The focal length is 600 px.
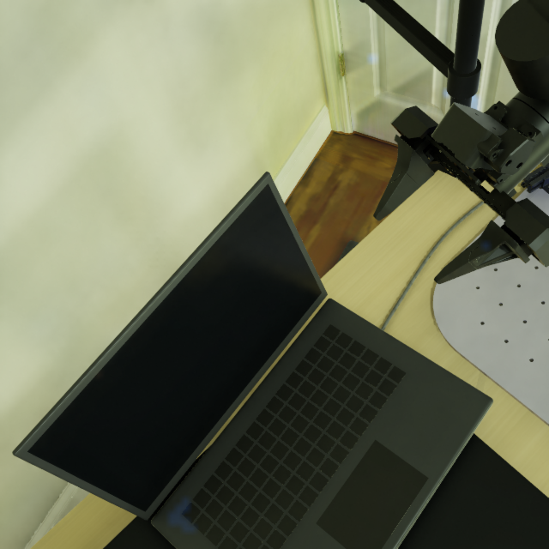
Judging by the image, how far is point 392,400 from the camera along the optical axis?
68.4cm

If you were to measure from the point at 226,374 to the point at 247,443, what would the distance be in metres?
0.09

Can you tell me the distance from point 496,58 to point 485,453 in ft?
4.31

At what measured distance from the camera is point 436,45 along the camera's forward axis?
0.82 meters

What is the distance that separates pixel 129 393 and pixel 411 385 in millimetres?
320

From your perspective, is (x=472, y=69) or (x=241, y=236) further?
(x=472, y=69)

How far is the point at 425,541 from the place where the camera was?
24.48 inches

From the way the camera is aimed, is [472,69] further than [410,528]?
Yes

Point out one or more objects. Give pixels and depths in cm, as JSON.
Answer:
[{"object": "laptop", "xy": [325, 434], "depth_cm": 68.0}]

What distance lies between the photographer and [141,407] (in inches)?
22.99

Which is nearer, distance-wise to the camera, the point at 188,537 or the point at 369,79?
the point at 188,537

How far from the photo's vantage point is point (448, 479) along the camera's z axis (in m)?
0.65

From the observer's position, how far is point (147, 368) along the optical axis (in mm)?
568

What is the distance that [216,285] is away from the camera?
1.948 feet

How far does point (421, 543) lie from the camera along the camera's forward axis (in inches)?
24.48

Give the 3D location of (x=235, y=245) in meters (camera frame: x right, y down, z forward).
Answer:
(-0.039, -0.028, 0.591)

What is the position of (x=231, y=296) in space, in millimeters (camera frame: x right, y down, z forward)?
(-45, 23, 618)

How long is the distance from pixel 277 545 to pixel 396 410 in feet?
0.64
